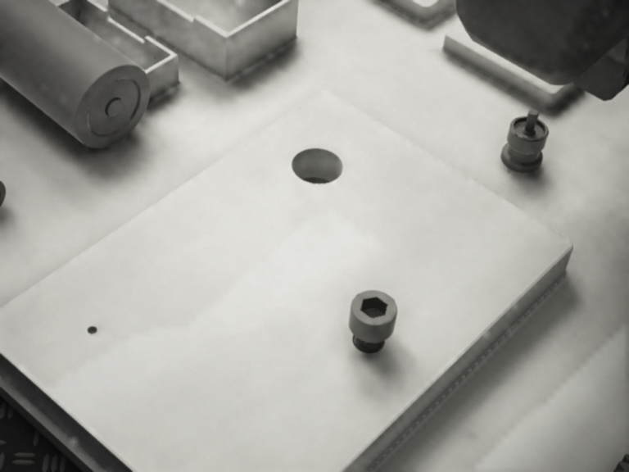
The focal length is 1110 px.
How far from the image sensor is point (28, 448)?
0.309 m

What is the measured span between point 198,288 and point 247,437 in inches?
2.09

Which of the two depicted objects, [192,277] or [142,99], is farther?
[142,99]

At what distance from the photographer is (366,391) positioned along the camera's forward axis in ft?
1.000

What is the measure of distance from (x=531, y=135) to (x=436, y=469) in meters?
0.133

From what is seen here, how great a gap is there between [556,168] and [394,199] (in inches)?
2.78

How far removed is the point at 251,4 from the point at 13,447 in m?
0.204

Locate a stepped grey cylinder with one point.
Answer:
(529, 147)

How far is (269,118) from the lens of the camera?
40.0 cm

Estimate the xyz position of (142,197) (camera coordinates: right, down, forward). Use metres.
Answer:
(-0.057, -0.013, 0.369)

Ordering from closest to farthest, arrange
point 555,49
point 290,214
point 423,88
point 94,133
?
1. point 555,49
2. point 290,214
3. point 94,133
4. point 423,88

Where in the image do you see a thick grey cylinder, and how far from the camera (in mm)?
[95,88], 362 mm

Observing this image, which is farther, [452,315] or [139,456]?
[452,315]

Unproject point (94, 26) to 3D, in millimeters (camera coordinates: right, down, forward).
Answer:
(-84, -80, 424)

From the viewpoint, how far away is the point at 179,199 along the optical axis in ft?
1.150

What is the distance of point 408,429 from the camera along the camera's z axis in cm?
31.2

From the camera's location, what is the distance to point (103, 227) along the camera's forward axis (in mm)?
358

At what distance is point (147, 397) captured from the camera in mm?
299

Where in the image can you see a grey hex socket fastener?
[375, 306]

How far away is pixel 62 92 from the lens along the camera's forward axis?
1.196ft
